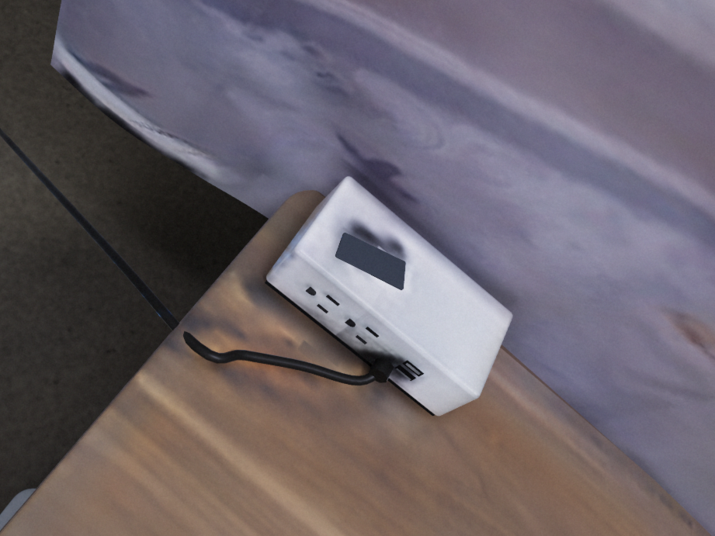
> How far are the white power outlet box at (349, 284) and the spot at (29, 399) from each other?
about 935 mm
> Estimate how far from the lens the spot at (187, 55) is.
about 465 mm
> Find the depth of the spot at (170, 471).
about 407 mm
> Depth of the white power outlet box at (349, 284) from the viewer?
about 451 mm
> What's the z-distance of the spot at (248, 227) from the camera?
about 1544 mm
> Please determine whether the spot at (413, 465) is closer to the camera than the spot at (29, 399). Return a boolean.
true
